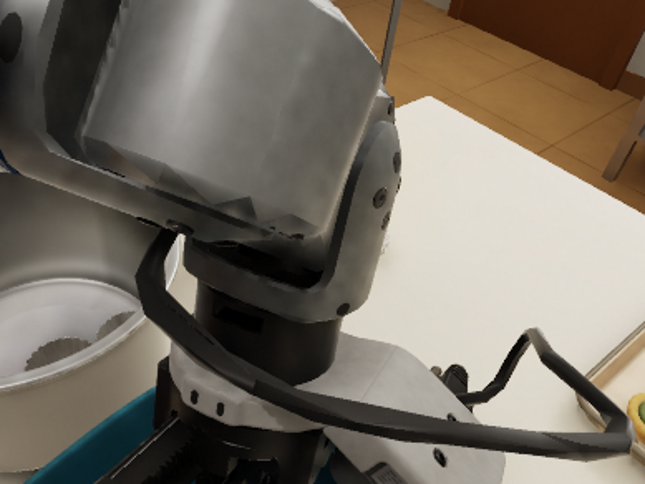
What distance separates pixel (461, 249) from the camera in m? about 0.615 m
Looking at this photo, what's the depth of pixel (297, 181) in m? about 0.110 m
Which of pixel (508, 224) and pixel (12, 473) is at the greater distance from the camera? pixel (508, 224)
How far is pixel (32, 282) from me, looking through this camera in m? about 0.508 m
